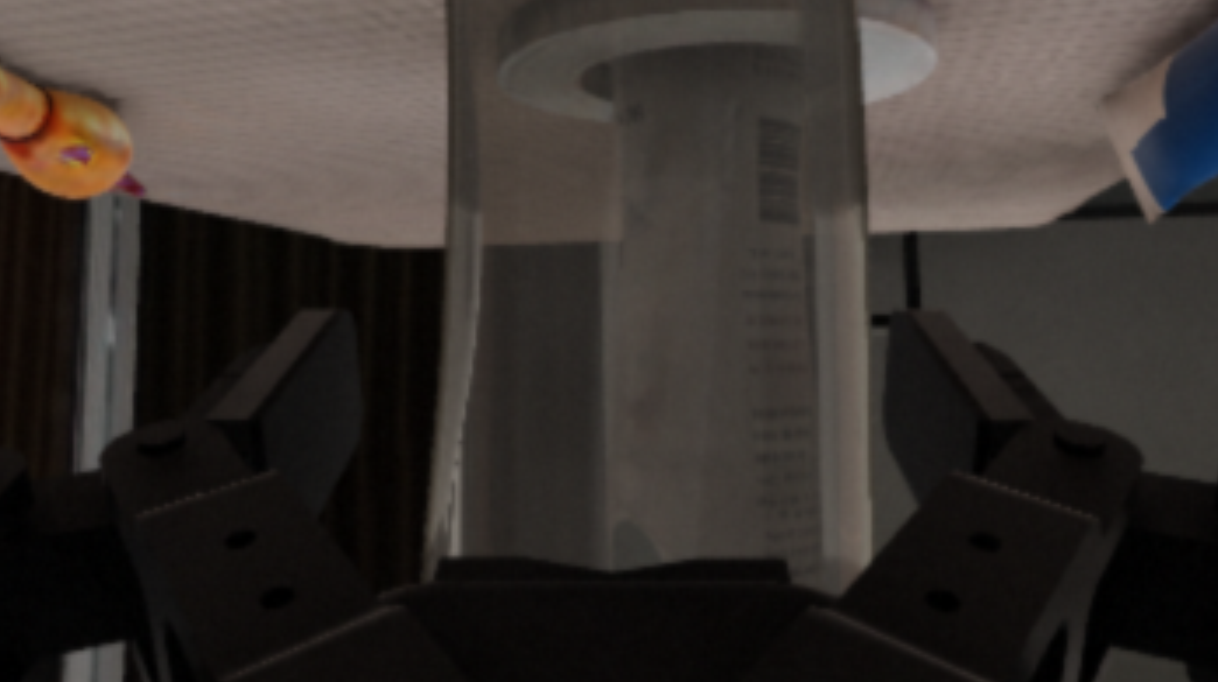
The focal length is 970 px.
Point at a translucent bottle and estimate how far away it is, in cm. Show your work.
Pixel: (656, 243)
Opposite edges: (448, 110), (864, 119)
Size in the image = √((864 - 448)² + (119 - 110)²) = 416 px
Actual size ≈ 5.1 cm
Distance = focal length · actual size / size in the image = 970 · 5.1 / 416 = 11.9 cm
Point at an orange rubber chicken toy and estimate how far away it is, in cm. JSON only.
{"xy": [57, 145], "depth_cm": 34.0}
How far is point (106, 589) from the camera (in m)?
0.099
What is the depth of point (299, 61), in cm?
31.9
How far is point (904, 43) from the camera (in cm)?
26.3
